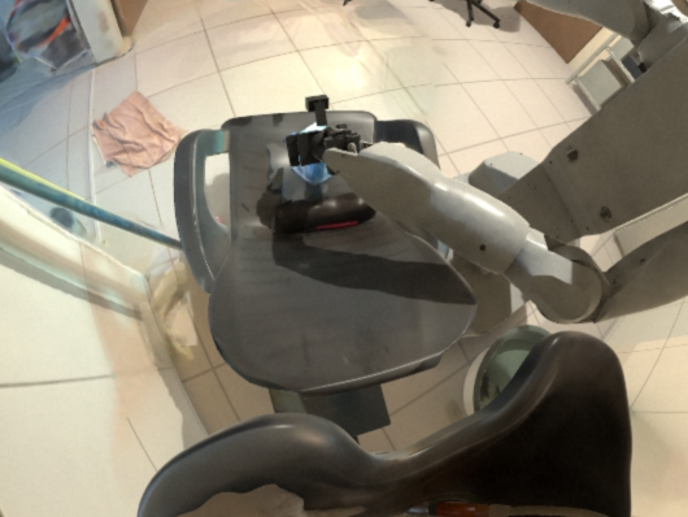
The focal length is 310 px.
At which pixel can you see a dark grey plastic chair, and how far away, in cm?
(334, 321), 45.7 cm

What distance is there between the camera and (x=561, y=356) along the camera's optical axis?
214 millimetres

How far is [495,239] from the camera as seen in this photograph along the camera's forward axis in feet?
1.314

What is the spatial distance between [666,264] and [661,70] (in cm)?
28.2

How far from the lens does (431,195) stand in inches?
16.86

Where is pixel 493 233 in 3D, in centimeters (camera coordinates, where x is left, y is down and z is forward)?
(-20.7, -3.5, 40.0)

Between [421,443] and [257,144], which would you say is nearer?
[421,443]

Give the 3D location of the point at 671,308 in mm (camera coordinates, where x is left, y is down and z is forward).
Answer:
(-1660, 276, 955)

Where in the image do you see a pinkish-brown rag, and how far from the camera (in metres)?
[125,144], 1.051 metres

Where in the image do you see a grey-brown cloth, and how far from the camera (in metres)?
(271, 512), 0.191 metres

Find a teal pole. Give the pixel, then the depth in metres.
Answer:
[114, 221], 0.490 metres

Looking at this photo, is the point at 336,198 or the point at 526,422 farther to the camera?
the point at 336,198

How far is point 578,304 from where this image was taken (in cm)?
36.4

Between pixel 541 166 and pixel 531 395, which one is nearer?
pixel 531 395

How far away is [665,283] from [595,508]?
0.350 m

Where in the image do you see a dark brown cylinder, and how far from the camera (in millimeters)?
[294, 222], 690 millimeters

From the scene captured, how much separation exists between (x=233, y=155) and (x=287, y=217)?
21.7 cm

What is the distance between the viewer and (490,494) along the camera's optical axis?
38.8 centimetres

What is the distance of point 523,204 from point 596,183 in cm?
24.2

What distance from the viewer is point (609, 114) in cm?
32.5

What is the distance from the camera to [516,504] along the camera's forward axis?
14.27 inches

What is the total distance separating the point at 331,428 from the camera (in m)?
0.187
